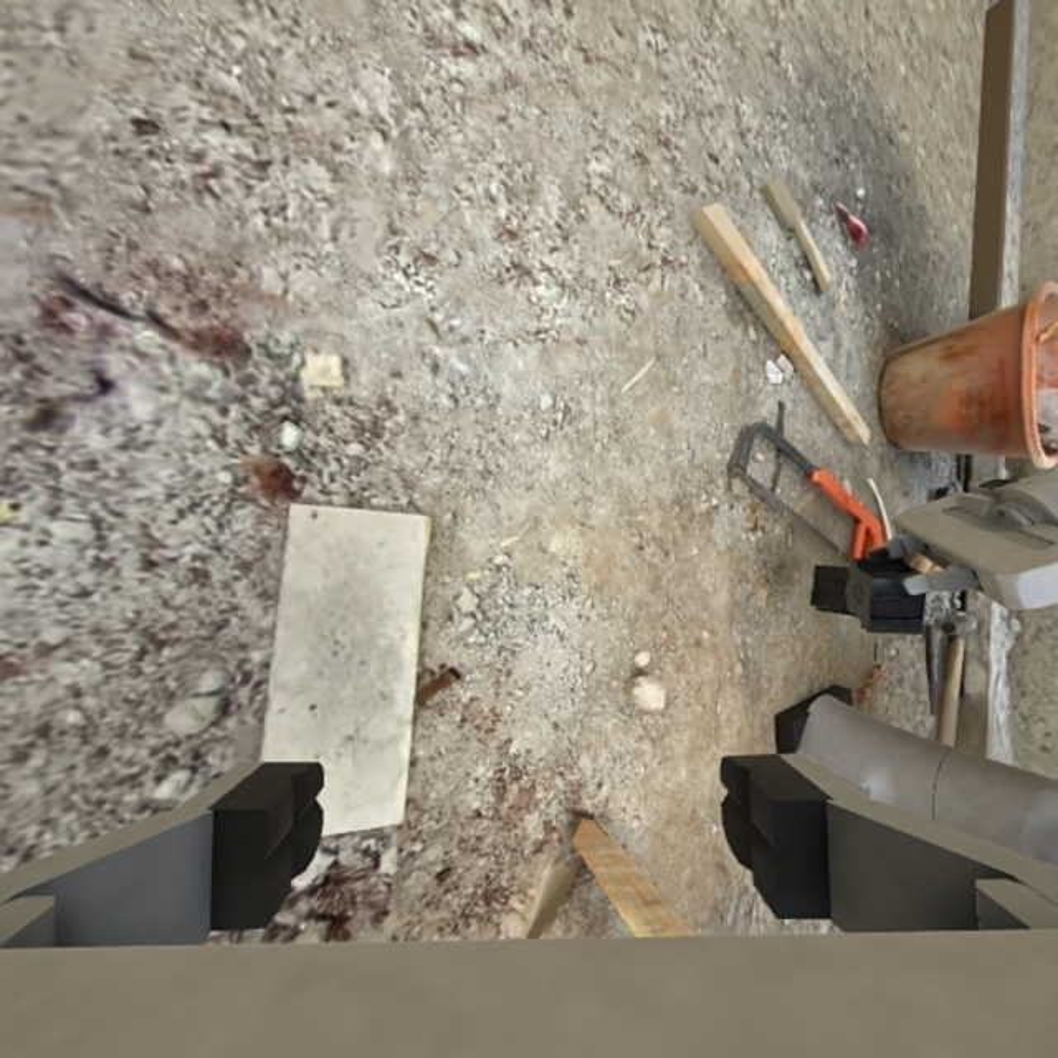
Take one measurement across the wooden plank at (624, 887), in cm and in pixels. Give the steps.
Real size ≈ 3.6 cm
Opposite edges: (610, 900), (643, 873)
Apparent size = √((643 − 610)² + (900 − 873)²) = 43 px
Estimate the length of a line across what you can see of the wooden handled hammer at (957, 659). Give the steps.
Real size ≈ 26.1 cm
Opposite edges: (955, 736), (959, 611)
Apparent size = √((959 − 955)² + (736 − 611)²) = 125 px
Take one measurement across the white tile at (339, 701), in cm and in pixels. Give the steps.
Real size ≈ 23.9 cm
Opposite edges: (328, 834), (357, 509)
Apparent size = √((357 − 328)² + (834 − 509)²) = 326 px
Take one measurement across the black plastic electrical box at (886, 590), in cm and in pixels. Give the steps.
Real size ≈ 8.4 cm
Opposite edges: (886, 557), (886, 633)
Apparent size = 633 − 557 = 76 px
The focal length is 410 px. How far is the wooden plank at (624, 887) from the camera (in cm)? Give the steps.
Depth = focal length × real size / apparent size = 410 × 3.6 / 43 = 34.3 cm
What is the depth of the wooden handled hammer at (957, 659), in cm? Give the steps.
Depth = focal length × real size / apparent size = 410 × 26.1 / 125 = 85.6 cm
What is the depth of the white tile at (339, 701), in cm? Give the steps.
Depth = focal length × real size / apparent size = 410 × 23.9 / 326 = 30.1 cm
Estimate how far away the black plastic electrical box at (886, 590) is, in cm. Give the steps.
Depth = focal length × real size / apparent size = 410 × 8.4 / 76 = 45.3 cm
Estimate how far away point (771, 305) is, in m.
0.556
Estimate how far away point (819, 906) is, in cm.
6.3
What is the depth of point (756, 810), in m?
0.068
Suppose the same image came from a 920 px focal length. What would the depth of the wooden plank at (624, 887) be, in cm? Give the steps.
Depth = focal length × real size / apparent size = 920 × 3.6 / 43 = 77.0 cm
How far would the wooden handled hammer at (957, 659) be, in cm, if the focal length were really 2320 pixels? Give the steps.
Depth = focal length × real size / apparent size = 2320 × 26.1 / 125 = 484.4 cm
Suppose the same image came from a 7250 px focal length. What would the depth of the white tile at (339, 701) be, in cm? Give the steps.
Depth = focal length × real size / apparent size = 7250 × 23.9 / 326 = 531.5 cm
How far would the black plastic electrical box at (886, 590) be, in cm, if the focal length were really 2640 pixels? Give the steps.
Depth = focal length × real size / apparent size = 2640 × 8.4 / 76 = 291.8 cm
